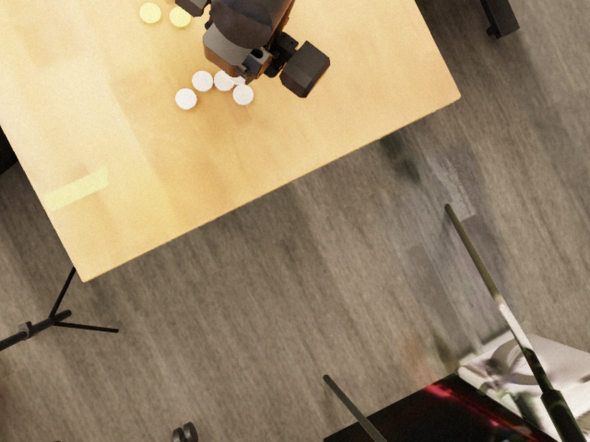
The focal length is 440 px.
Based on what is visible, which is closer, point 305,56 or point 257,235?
point 305,56

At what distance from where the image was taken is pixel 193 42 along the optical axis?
62.1cm

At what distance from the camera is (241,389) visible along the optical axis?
1354 millimetres

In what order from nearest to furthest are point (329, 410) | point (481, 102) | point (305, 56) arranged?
1. point (305, 56)
2. point (329, 410)
3. point (481, 102)

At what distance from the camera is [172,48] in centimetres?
61.7

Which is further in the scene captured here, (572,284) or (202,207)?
(572,284)

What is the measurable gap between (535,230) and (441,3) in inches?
32.42

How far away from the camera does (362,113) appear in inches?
25.46

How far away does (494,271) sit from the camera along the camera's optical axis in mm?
1463

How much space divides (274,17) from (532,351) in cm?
82.6

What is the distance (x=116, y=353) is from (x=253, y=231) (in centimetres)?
53.7

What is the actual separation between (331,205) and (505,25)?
0.79m

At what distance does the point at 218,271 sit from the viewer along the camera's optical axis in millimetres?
1355

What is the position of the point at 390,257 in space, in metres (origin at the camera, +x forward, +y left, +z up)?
(1.421, -0.307, -0.117)

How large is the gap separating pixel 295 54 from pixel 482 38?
123.7 centimetres

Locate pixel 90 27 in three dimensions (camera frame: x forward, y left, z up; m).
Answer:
(0.605, 0.276, 0.262)

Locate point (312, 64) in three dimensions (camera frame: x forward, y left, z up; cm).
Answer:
(50.8, -2.1, 17.9)

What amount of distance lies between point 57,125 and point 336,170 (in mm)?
927

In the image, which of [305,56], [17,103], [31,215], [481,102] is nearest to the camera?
[305,56]

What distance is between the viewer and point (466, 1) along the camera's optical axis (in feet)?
4.84

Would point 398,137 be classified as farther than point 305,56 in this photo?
Yes

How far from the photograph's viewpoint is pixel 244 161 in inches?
24.58

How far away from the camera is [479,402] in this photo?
3.943ft
